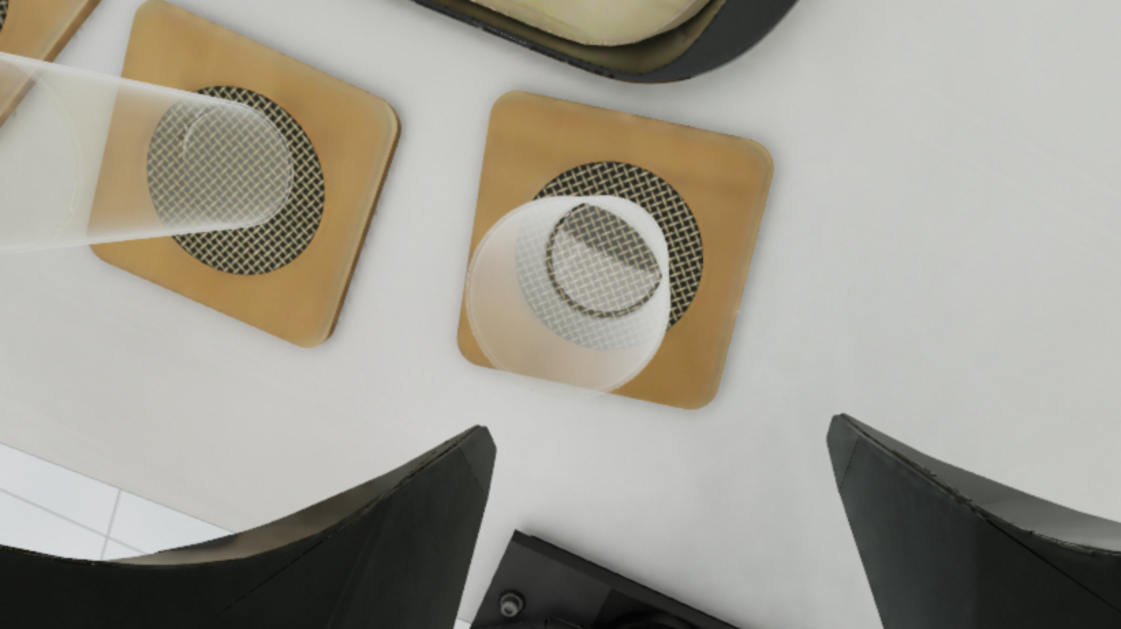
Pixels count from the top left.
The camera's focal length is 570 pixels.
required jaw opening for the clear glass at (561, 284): 7.9 centimetres
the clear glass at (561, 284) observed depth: 30.7 centimetres
